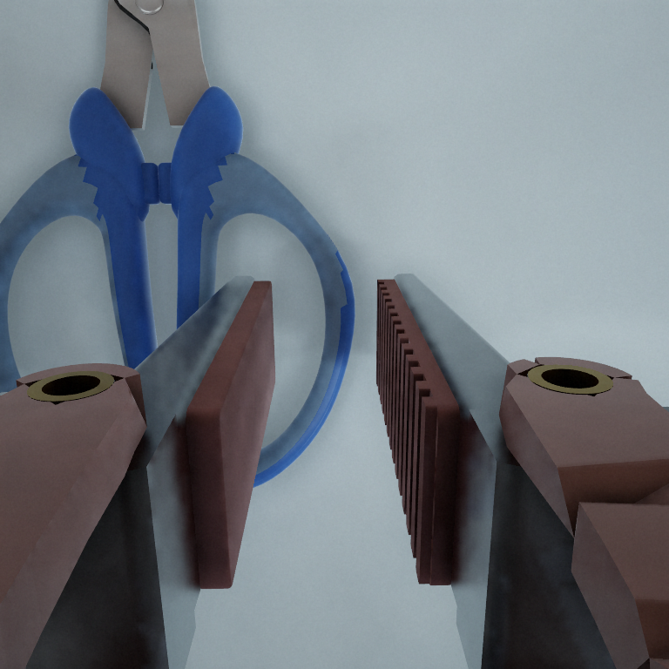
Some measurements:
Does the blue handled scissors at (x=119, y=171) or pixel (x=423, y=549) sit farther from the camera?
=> The blue handled scissors at (x=119, y=171)
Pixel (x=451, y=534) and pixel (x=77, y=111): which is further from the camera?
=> Pixel (x=77, y=111)
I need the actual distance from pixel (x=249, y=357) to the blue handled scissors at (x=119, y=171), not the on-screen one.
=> About 0.054 m
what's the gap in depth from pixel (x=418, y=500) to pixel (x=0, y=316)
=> About 0.055 m
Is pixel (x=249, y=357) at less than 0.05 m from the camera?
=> No
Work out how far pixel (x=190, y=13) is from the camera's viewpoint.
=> About 0.111 m
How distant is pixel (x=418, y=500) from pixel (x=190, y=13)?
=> About 0.096 m
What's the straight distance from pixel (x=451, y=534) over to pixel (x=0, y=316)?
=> About 0.096 m
